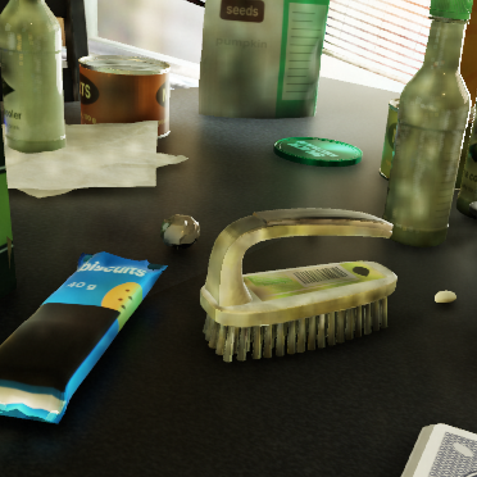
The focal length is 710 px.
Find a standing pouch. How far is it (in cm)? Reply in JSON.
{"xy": [268, 35], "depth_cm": 78.0}
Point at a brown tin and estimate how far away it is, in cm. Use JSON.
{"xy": [122, 81], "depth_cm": 64.4}
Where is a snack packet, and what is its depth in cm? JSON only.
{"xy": [22, 382], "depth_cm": 28.0}
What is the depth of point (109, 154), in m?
0.590
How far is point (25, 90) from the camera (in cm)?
55.6
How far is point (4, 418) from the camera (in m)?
0.280
